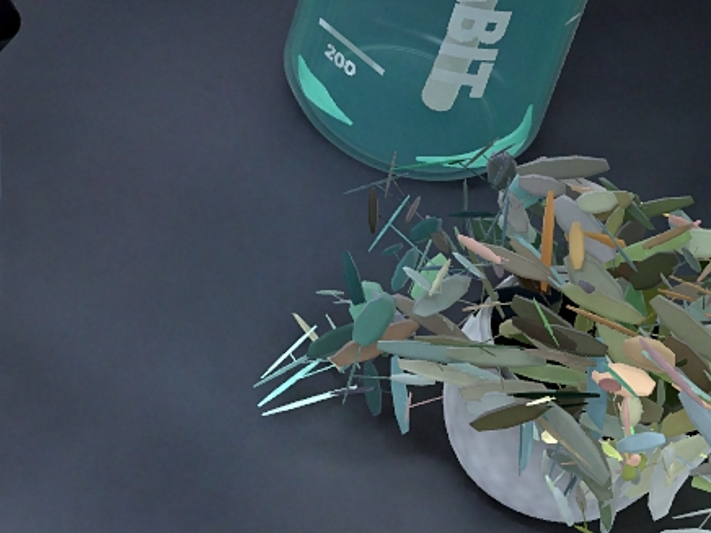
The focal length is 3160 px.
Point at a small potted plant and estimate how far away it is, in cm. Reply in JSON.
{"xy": [545, 352], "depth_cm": 75.8}
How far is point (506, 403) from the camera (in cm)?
75.5
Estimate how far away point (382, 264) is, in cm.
86.2
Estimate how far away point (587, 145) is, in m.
0.92
